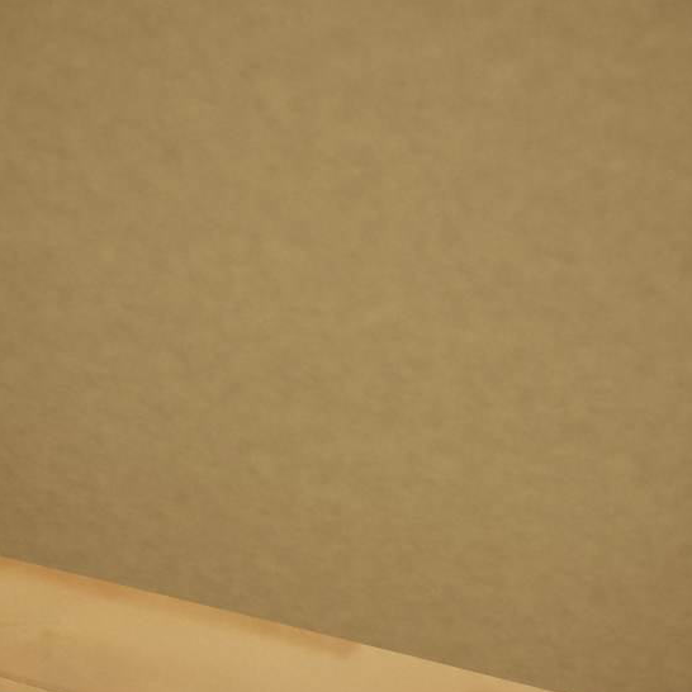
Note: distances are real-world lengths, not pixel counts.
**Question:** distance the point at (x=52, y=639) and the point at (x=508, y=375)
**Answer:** 15.4 cm

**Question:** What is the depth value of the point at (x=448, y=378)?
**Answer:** 32.8 cm

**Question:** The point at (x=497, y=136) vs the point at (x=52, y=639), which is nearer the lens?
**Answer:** The point at (x=497, y=136)

